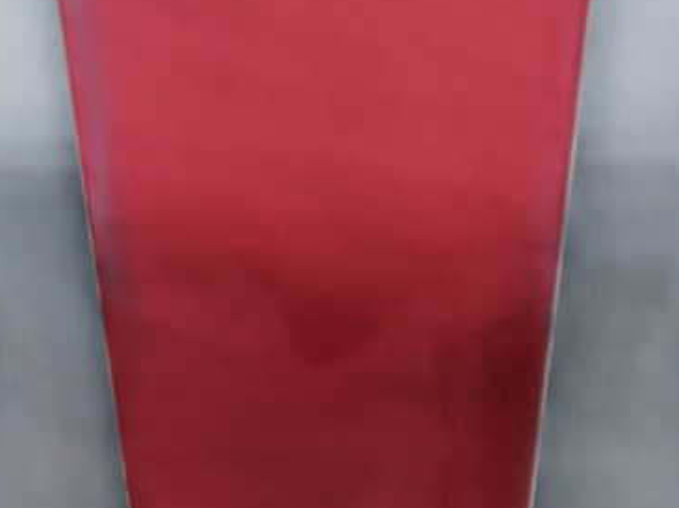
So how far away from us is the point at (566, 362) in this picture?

It's about 144 mm away.

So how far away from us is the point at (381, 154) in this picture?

It's about 113 mm away.

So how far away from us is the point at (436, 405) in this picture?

It's about 130 mm away.

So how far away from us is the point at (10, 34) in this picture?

It's about 122 mm away.

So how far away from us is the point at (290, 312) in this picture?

It's about 123 mm away.

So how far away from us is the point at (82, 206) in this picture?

It's about 133 mm away.

